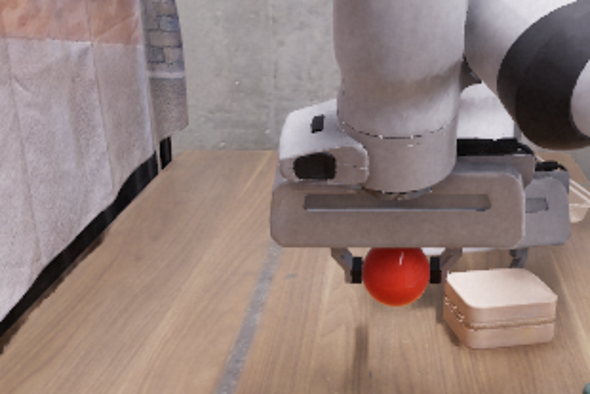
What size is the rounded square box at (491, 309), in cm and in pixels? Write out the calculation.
True size ≈ 12.0 cm
Edges: (443, 309), (555, 309)
Size in pixels = 555 − 443 = 112 px
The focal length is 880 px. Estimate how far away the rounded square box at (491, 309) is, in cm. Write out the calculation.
Distance from the camera = focal length × true size / size in pixels = 880 × 12.0 / 112 = 94.3 cm
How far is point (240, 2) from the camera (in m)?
1.589
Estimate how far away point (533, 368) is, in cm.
86.8
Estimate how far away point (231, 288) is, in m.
1.063
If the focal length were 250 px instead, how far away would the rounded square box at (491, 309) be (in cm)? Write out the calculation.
Distance from the camera = focal length × true size / size in pixels = 250 × 12.0 / 112 = 26.8 cm
